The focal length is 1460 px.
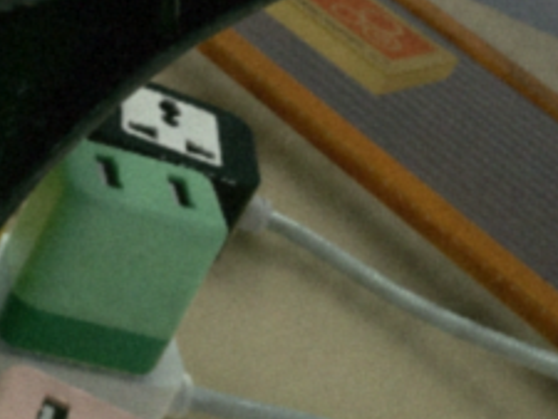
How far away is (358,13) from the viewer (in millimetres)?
622

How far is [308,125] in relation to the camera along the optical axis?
53.1 cm

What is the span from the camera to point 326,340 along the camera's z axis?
0.465 meters

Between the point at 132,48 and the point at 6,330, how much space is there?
0.091 metres

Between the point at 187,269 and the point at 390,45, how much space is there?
297 mm

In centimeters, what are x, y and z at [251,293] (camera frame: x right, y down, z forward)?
(-0.9, 2.7, 46.7)

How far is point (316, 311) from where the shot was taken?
0.477 metres

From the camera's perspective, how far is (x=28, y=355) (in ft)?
1.101

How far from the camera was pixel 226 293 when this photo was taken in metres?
0.460

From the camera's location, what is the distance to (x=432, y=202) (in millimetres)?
523

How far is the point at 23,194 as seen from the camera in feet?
0.928

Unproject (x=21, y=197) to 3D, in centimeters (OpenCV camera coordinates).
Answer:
(-5.0, -0.2, 28.3)
